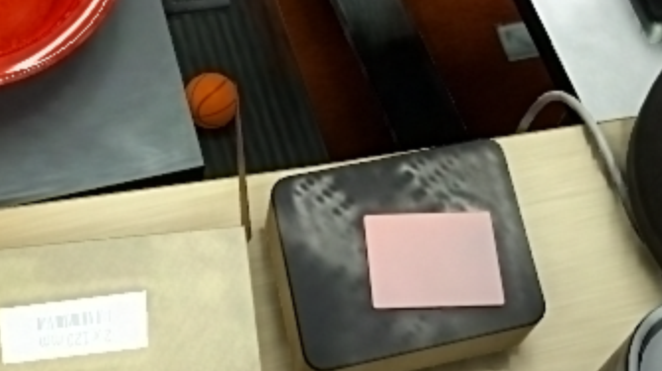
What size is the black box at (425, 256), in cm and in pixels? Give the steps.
Actual size: about 12.5 cm
Endpoints: (278, 289), (525, 234)
Size in pixels = sqrt((525 - 278)^2 + (289 - 234)^2) = 253 px
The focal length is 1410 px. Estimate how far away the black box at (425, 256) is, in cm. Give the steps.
Distance from the camera = focal length * actual size / size in pixels = 1410 * 12.5 / 253 = 69.7 cm
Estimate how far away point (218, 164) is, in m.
1.572
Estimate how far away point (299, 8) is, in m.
1.674
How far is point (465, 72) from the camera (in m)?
1.644
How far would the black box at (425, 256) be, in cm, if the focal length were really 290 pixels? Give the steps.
Distance from the camera = focal length * actual size / size in pixels = 290 * 12.5 / 253 = 14.3 cm
